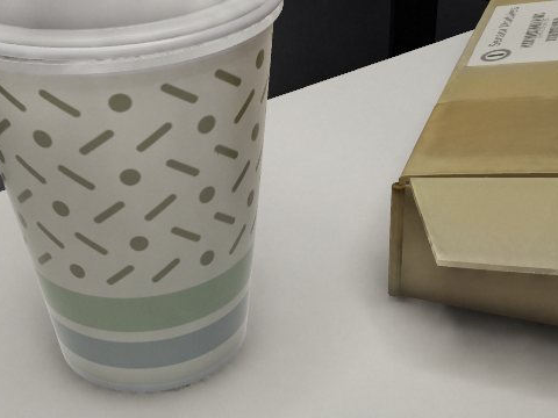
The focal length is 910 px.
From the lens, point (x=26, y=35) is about 20.3 centimetres away.
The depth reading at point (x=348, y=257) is 33.3 centimetres.
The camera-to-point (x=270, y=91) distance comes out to 179.8 centimetres.
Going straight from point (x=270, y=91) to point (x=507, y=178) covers 154.1 centimetres.
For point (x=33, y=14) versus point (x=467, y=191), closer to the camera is point (x=33, y=14).
